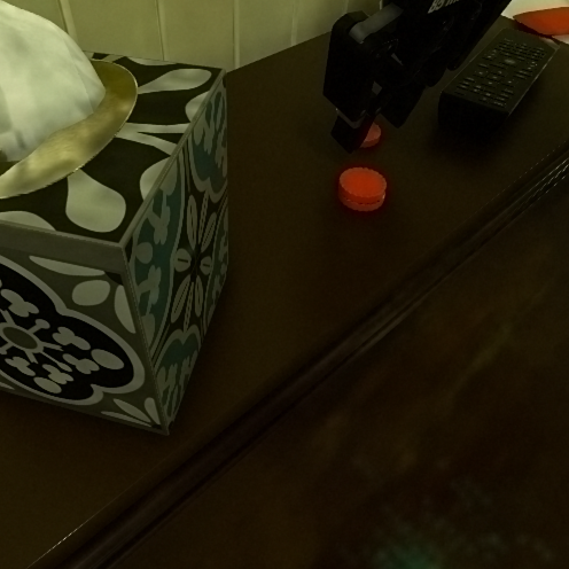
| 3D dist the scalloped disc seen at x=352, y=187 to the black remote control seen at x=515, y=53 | 24.0 cm |
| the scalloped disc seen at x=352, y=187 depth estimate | 33.9 cm |
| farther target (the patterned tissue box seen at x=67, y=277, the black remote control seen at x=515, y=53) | the black remote control |
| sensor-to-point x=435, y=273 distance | 31.9 cm |
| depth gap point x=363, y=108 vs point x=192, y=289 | 6.0 cm |
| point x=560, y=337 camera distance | 37.7 cm |
